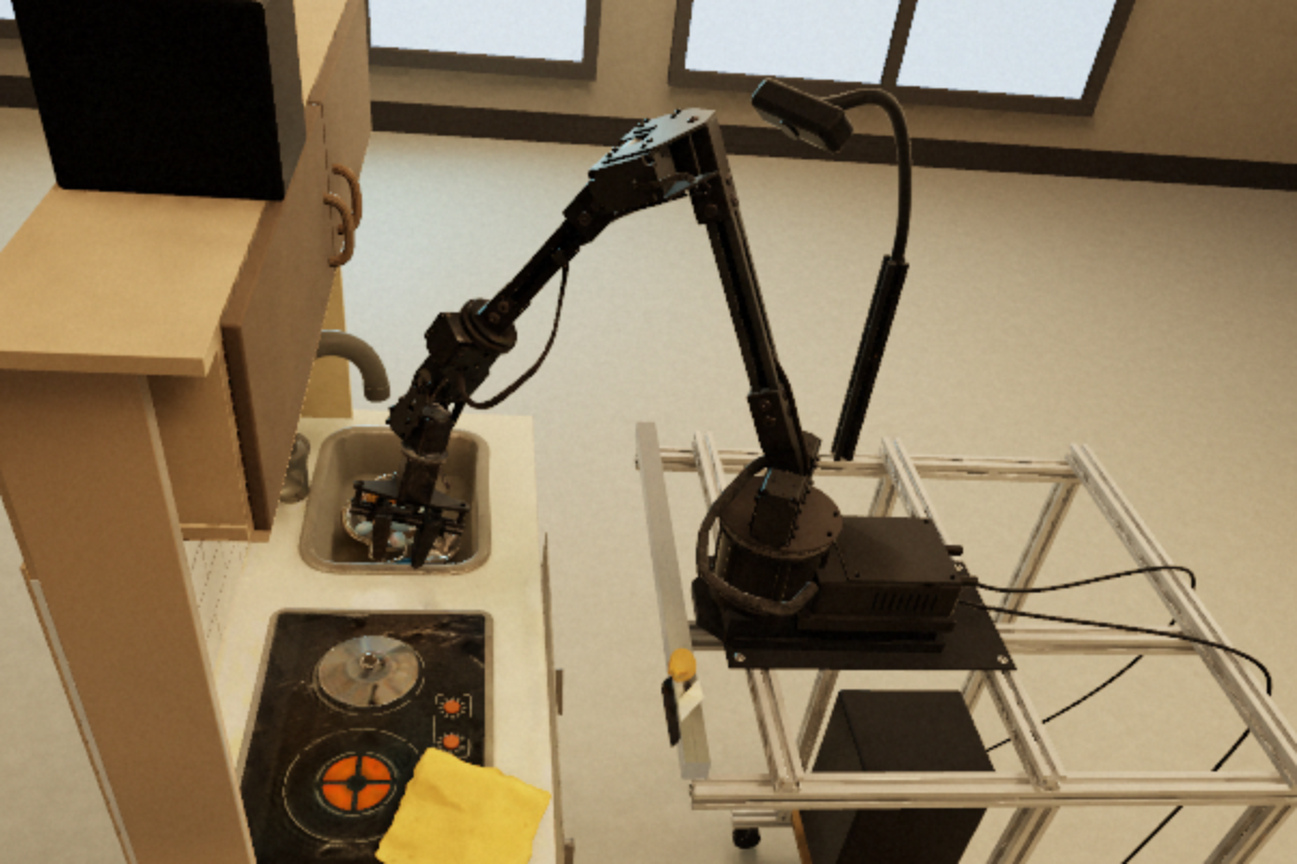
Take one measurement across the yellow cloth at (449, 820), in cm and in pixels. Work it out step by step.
Physical size ≈ 10.2 cm
Opposite edges: (400, 804), (532, 848)
Apparent size = √((532 - 400)² + (848 - 804)²) = 139 px
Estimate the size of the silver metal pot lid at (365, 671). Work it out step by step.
Physical size ≈ 8.3 cm
Opposite edges: (319, 671), (419, 671)
Apparent size = 419 - 319 = 100 px
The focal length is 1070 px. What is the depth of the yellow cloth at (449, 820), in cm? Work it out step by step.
Depth = focal length × physical size / apparent size = 1070 × 10.2 / 139 = 78.5 cm
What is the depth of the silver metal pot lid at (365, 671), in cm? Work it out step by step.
Depth = focal length × physical size / apparent size = 1070 × 8.3 / 100 = 88.8 cm
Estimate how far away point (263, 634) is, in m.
0.929
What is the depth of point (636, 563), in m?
2.109
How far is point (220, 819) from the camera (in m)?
0.672
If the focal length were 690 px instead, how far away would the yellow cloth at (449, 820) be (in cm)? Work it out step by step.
Depth = focal length × physical size / apparent size = 690 × 10.2 / 139 = 50.6 cm
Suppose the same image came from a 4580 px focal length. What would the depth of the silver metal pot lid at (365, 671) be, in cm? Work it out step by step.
Depth = focal length × physical size / apparent size = 4580 × 8.3 / 100 = 380.1 cm
